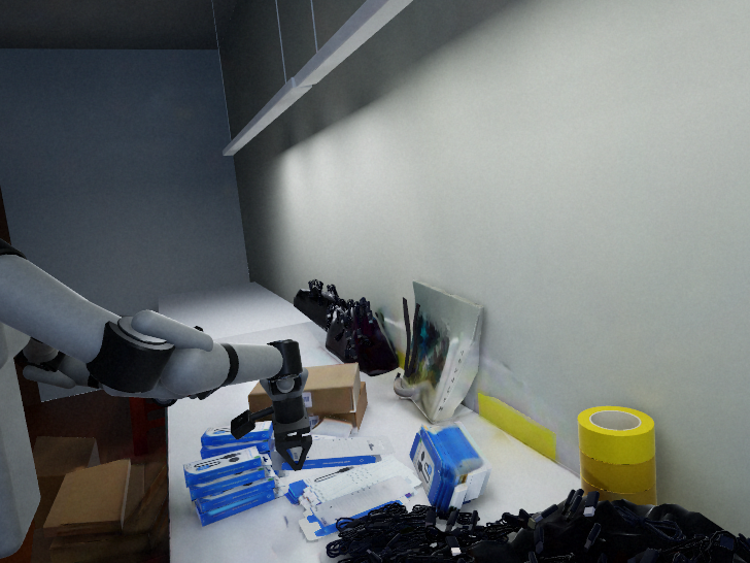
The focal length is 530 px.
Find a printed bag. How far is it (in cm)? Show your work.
Pixel: (432, 375)
Edge pixels: (430, 421), (445, 291)
Span in the image = √((445 − 430)² + (421 − 291)²) = 131 px
Physical span ≈ 35.6 cm
Distance from the camera = focal length × physical span ÷ span in the image = 530 × 35.6 ÷ 131 = 144.0 cm
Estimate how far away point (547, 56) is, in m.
1.015
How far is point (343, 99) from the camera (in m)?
2.045
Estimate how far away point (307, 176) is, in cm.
266.1
